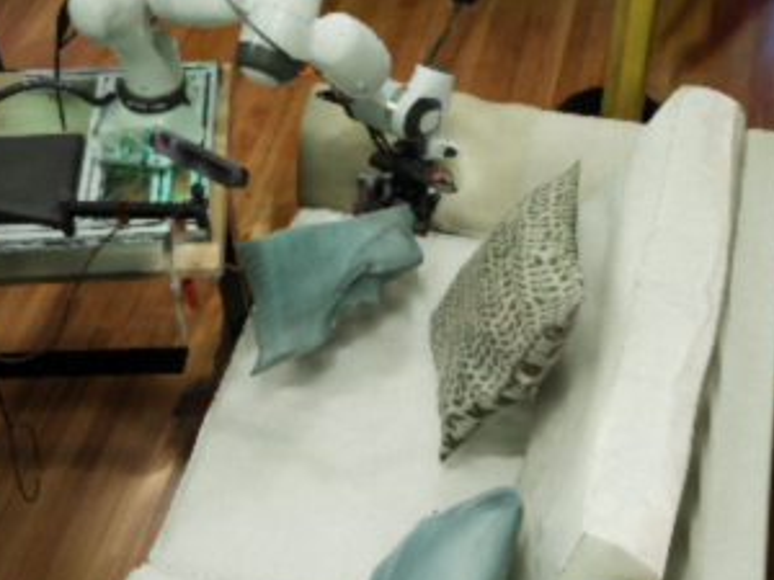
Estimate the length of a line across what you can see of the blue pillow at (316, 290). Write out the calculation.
Real span ≈ 30.7 cm
Opposite edges: (255, 304), (410, 271)
Apparent span = sqrt((410 - 255)^2 + (304 - 271)^2) = 158 px
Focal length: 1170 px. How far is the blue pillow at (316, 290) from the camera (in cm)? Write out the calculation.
Depth = focal length * real span / apparent span = 1170 * 30.7 / 158 = 227.3 cm
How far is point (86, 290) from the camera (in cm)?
315.5
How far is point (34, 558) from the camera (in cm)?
265.9
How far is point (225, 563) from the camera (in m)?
2.09
